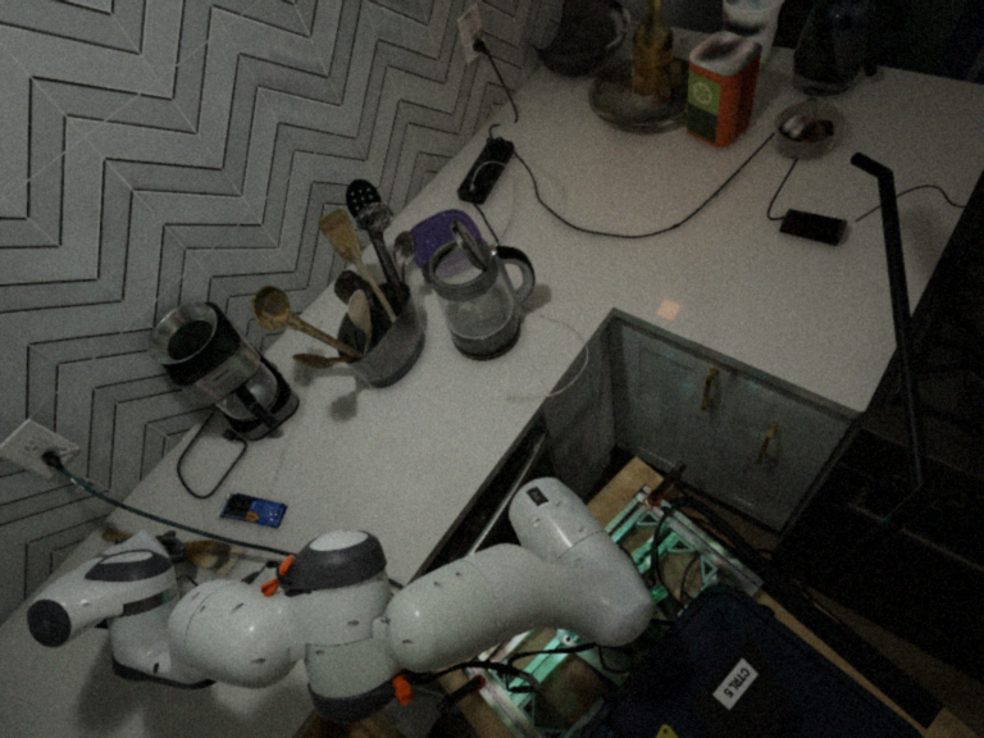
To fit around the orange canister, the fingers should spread 0.15 meters.
